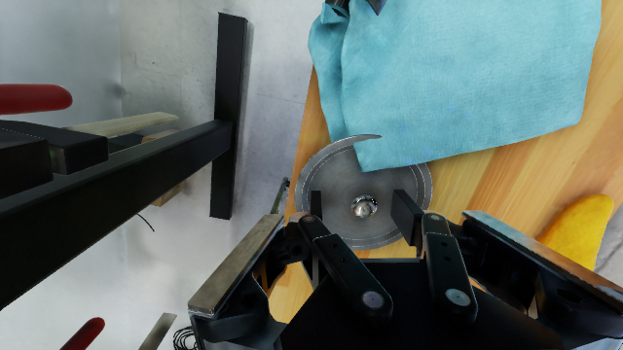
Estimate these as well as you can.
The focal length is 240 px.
I'm checking: pixel column 433, row 149 further than 200 mm from the camera? Answer: no
Depth estimate for pixel column 531, row 20, please. Answer in mm. Leave out the unit. Answer: 132
Distance of pixel column 350, row 90 from the lens in mm? Leave out the unit. Answer: 144
